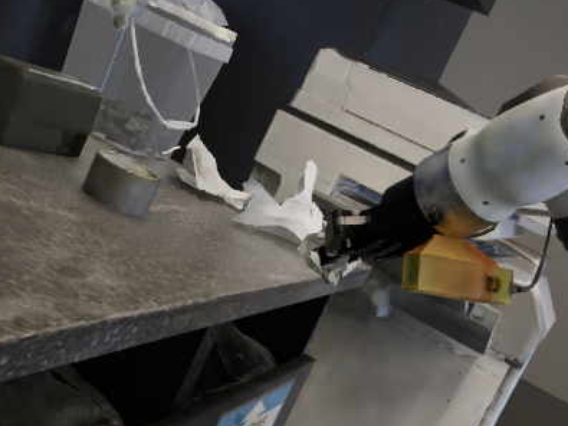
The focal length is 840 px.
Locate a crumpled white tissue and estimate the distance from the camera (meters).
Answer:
[335,275], 0.959 meters

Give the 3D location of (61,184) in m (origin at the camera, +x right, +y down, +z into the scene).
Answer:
(-0.260, -0.033, 0.970)

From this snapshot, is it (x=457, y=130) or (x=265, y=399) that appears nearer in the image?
(x=265, y=399)

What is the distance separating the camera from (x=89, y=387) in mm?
974

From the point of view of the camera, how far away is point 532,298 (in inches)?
63.03

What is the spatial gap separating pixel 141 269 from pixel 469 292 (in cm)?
31.5

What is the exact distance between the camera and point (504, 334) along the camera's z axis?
63.74 inches

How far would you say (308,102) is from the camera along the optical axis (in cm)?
177.3

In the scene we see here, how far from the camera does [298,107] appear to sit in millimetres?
1781

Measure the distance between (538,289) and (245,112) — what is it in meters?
0.89

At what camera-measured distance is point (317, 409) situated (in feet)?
5.77

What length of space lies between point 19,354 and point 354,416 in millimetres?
1264

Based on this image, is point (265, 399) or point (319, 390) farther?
point (319, 390)

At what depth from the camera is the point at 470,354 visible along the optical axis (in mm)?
1654

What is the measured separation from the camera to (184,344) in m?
0.96

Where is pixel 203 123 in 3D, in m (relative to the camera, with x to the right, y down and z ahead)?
(-0.196, -0.219, 2.039)

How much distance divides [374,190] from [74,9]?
692 mm

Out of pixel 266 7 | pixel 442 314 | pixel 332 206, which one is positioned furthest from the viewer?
pixel 266 7
